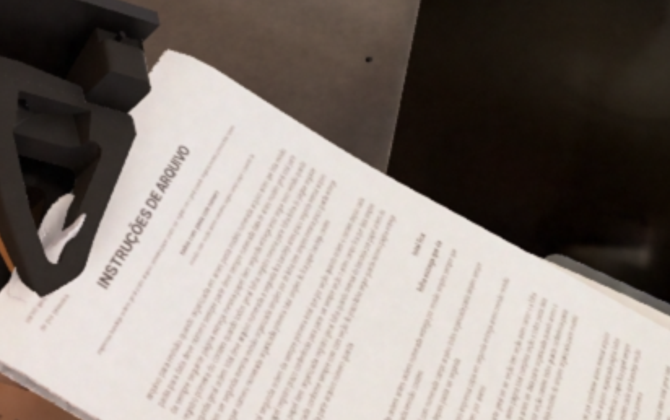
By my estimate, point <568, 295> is 0.94 m from the camera.
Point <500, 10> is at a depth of 2.29 m.
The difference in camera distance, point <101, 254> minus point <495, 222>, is -1.27 m.
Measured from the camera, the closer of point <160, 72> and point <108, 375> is point <108, 375>.
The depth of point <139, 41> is 0.85 m.
